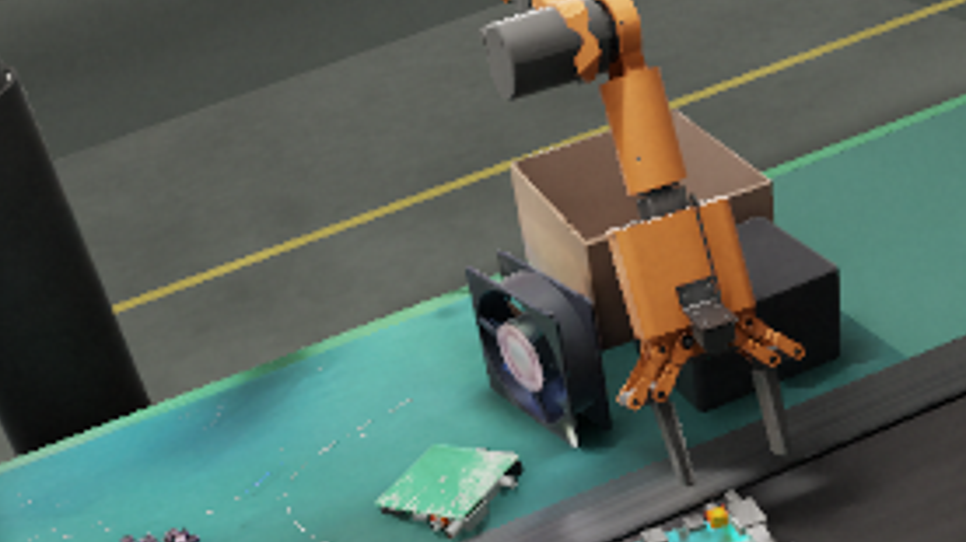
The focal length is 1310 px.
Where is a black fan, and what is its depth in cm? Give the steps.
Location: (561, 344)
Opposite edges: (524, 262), (559, 436)
Apparent size = sqrt((559 - 524)^2 + (436 - 262)^2) = 177 px
Real size: about 15.1 cm
Distance from the camera = focal length * real size / apparent size = 1310 * 15.1 / 177 = 111.8 cm
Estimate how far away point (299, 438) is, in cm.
120.7
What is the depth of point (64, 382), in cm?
131.5
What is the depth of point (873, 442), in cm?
103.7
